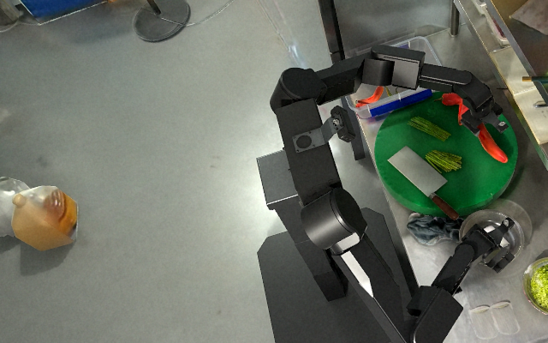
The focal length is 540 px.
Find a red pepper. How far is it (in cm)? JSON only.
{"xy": [489, 144], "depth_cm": 176.4}
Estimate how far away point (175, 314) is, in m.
2.728
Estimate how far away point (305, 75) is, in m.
1.509
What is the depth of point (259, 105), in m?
3.226
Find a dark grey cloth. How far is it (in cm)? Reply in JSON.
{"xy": [441, 225], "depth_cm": 176.8}
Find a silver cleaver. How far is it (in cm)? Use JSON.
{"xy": [428, 181], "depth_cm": 179.5}
